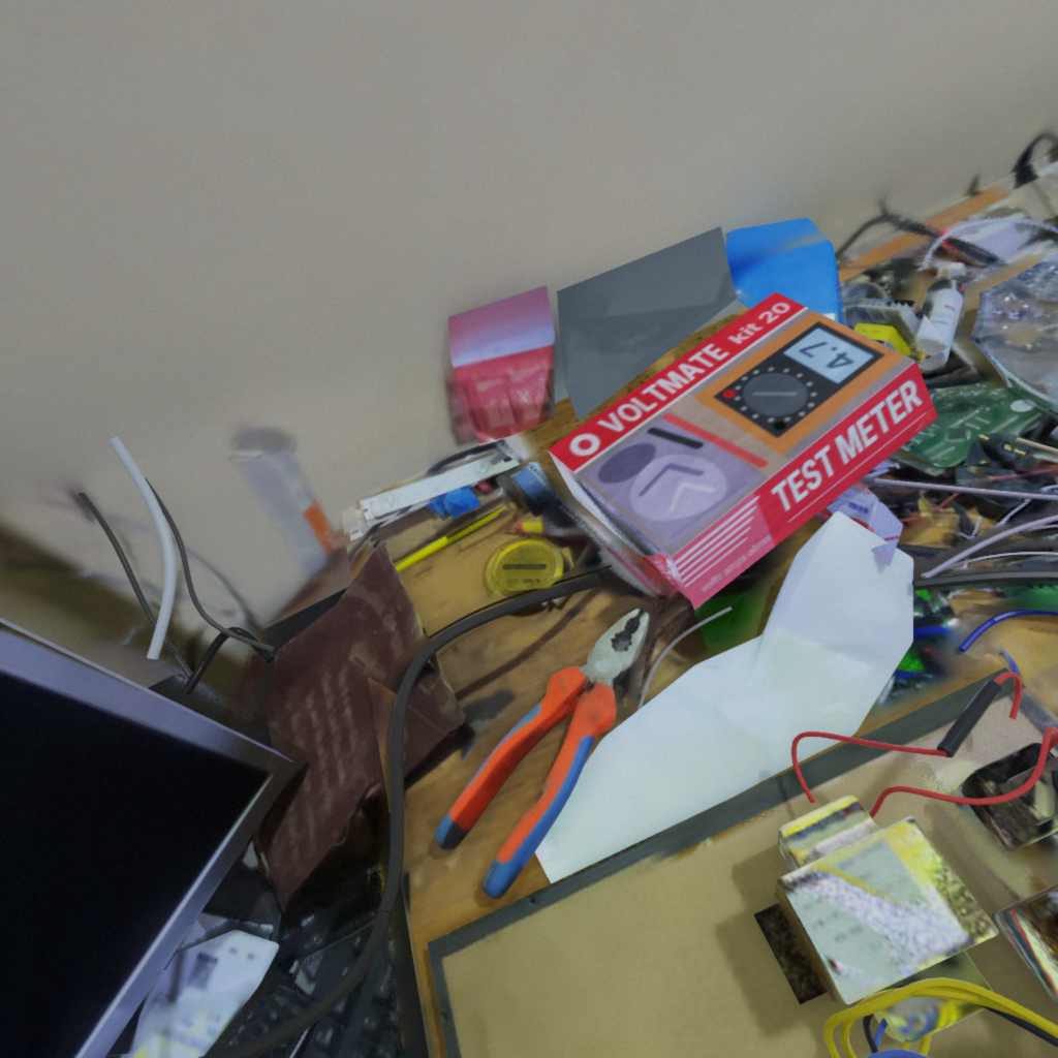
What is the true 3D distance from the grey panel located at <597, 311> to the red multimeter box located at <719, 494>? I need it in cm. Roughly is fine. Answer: It's about 21cm.
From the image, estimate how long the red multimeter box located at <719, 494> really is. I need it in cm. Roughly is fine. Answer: Approximately 20cm.
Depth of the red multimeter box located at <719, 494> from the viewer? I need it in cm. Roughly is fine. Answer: The depth is 37cm.
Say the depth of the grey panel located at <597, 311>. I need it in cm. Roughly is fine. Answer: About 49cm.
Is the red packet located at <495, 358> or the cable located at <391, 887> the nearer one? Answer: The cable is nearer the lens.
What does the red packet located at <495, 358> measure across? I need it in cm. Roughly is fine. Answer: 9cm
